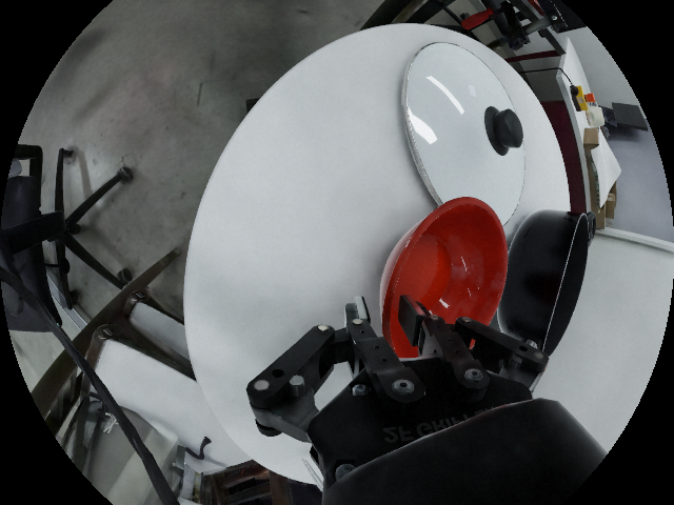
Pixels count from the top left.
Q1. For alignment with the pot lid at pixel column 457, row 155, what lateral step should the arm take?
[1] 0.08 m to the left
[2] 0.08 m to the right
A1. 2

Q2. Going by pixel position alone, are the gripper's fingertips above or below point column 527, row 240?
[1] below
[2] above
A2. 1

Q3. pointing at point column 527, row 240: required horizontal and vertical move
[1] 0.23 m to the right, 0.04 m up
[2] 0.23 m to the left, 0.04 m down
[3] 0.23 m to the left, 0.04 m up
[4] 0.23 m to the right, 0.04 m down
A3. 1

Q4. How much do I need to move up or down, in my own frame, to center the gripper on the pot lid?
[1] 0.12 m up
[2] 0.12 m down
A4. 1

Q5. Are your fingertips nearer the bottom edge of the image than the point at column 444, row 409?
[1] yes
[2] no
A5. 2

